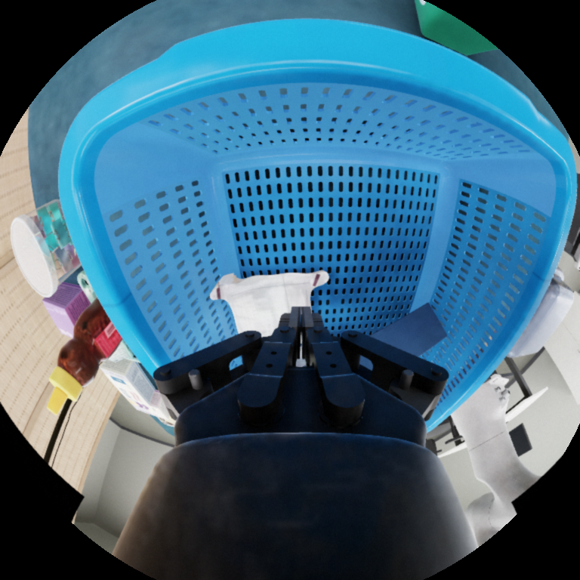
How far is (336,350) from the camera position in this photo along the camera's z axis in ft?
0.28

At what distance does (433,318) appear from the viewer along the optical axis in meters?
0.17

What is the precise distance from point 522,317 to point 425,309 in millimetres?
94

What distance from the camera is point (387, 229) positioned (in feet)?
0.54

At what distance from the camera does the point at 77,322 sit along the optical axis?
164 mm

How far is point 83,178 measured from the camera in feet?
0.17

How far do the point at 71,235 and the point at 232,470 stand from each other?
108mm

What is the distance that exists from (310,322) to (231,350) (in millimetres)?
51

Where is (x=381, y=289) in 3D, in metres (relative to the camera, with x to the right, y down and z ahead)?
(0.089, 0.000, 0.203)

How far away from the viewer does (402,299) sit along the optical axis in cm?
20.5

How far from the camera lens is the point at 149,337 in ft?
0.34

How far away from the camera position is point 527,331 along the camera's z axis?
0.840ft

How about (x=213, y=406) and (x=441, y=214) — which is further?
(x=441, y=214)

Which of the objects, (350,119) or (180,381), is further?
(350,119)

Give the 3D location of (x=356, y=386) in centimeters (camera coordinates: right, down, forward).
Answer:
(2.0, 3.0, 6.1)

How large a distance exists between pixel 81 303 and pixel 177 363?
10.18 inches

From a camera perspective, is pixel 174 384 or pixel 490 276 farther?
pixel 490 276
